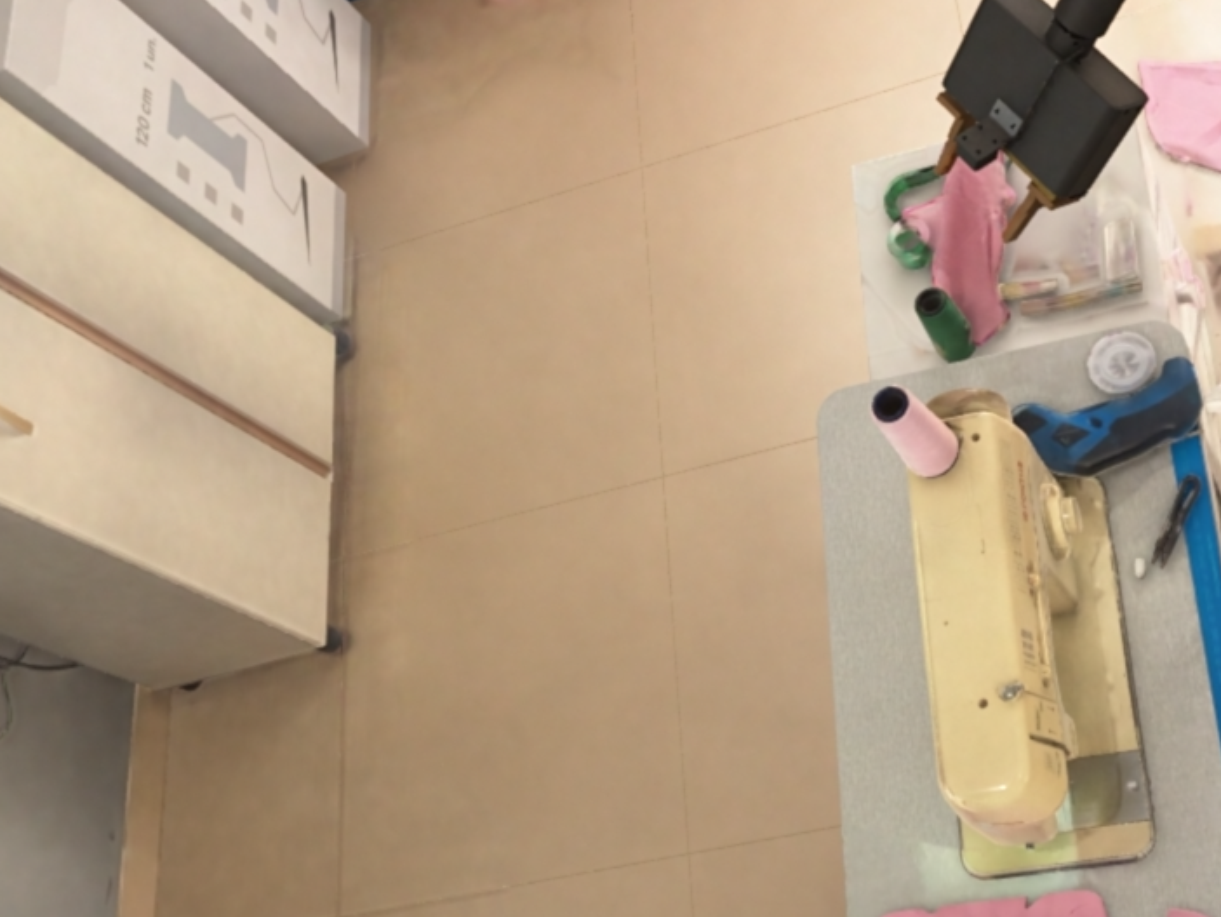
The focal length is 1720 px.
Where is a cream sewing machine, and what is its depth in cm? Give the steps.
Location: (990, 550)
Edges: (985, 390), (1056, 871)
Apparent span = sqrt((1056 - 985)**2 + (871 - 390)**2) = 486 px
Real span ~ 44.5 cm
Depth = focal length * real span / apparent span = 1720 * 44.5 / 486 = 157.5 cm
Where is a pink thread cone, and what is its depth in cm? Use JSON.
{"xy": [919, 449], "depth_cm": 148.5}
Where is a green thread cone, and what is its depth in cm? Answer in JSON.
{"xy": [940, 324], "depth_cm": 178.8}
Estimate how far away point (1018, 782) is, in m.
1.401
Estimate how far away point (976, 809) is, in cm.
141.8
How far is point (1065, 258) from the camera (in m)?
1.868
